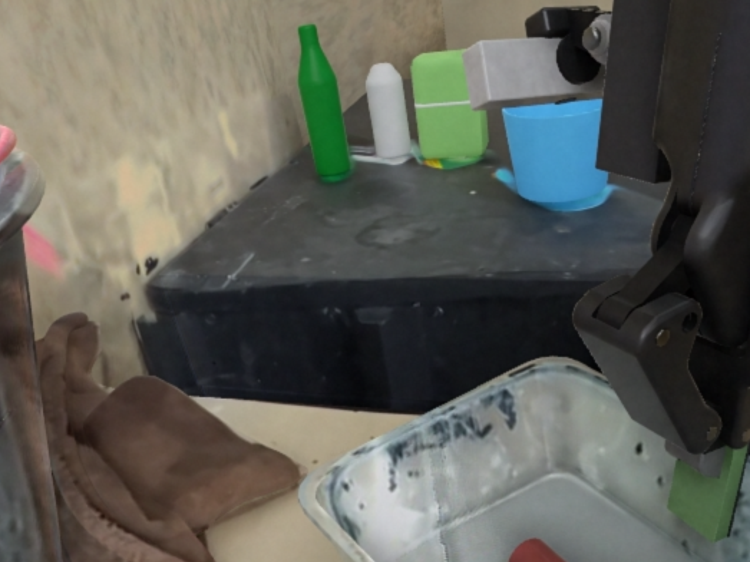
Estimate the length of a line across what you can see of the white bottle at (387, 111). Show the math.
Actual size ≈ 12.2 cm
Edges: (381, 63), (394, 157)
Apparent size = sqrt((394 - 381)^2 + (157 - 63)^2) = 95 px
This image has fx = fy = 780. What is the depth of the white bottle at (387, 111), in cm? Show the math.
Distance from the camera = focal length * actual size / apparent size = 780 * 12.2 / 95 = 100.2 cm
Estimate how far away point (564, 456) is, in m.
0.34
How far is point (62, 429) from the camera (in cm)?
35.1
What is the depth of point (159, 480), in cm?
39.4
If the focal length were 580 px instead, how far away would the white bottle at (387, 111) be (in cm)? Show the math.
Distance from the camera = focal length * actual size / apparent size = 580 * 12.2 / 95 = 74.5 cm
